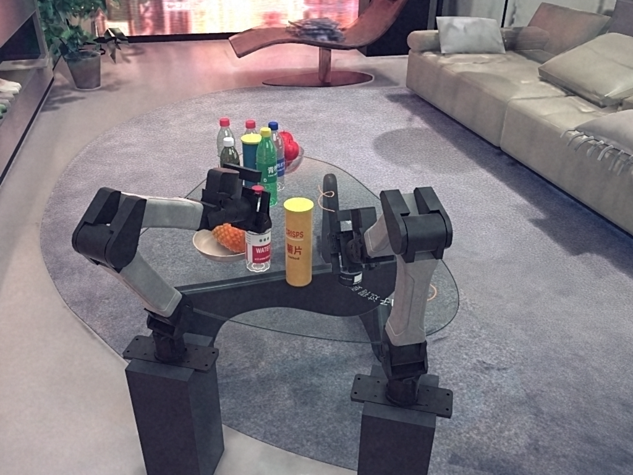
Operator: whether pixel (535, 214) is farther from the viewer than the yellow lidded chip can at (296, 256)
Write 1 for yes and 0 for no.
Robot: 1
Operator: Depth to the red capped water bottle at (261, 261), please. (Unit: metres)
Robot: 1.44
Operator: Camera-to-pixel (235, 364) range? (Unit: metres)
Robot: 1.75
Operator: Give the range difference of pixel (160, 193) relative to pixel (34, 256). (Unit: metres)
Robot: 0.47
